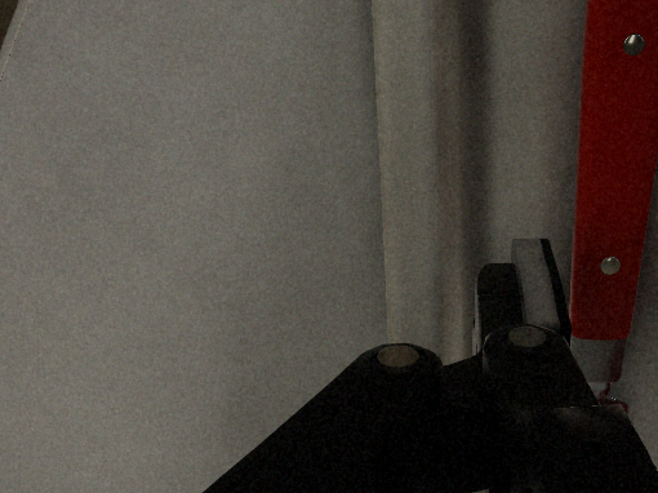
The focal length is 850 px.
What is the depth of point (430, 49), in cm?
16.3
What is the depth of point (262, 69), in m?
0.20
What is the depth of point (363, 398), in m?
0.11
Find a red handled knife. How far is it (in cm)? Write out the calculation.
Pixel: (607, 248)
Edges: (575, 182), (652, 191)
Apparent span = √((652 - 575)² + (191 - 182)²) = 78 px
True span ≈ 1.7 cm
Distance from the camera = focal length × true span / apparent span = 850 × 1.7 / 78 = 18.5 cm
